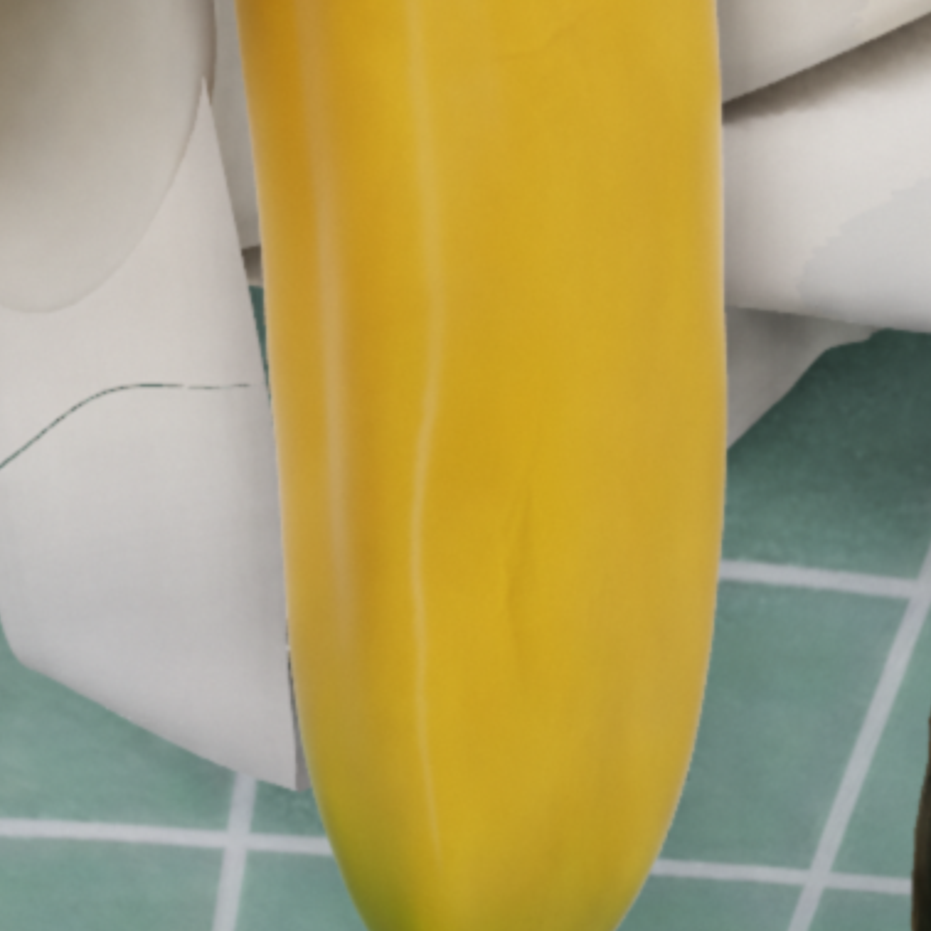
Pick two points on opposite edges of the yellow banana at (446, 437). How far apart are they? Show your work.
True size ≈ 3.4 cm
Edges: (276, 455), (726, 409)
Apparent size = √((726 - 276)² + (455 - 409)²) = 452 px
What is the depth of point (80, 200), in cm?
15.6
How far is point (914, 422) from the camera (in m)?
0.225
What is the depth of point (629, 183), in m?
0.135
